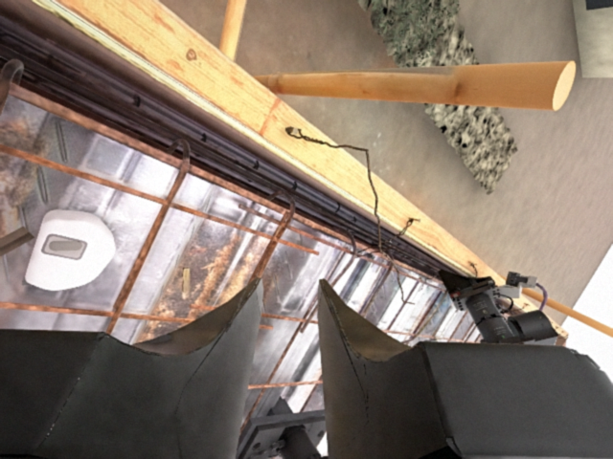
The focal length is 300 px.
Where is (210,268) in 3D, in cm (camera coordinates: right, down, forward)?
(-15.0, 6.0, 47.3)

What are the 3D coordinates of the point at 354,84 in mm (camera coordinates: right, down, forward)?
(110, -329, 689)

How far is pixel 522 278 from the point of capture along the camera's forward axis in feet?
2.186

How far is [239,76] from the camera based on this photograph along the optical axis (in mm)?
253

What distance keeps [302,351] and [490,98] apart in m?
0.559

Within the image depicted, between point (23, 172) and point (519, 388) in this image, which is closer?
point (519, 388)

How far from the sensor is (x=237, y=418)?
10.5 cm

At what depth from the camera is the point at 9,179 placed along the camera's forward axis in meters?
0.301

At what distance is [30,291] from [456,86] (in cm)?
65.0

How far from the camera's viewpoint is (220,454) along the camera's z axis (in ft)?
0.284

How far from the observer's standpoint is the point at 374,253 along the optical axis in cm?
61.4

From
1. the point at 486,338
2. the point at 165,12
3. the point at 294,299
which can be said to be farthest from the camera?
the point at 486,338

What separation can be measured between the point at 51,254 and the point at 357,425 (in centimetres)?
32.7

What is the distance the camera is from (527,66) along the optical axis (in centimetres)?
44.2

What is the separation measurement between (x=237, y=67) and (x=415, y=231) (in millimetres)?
376

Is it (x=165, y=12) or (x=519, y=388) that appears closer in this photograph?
(x=519, y=388)

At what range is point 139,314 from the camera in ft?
1.242

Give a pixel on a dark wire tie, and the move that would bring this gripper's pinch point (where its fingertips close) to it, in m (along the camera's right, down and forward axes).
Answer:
[368, 160], offset (0.054, -0.074, 0.085)
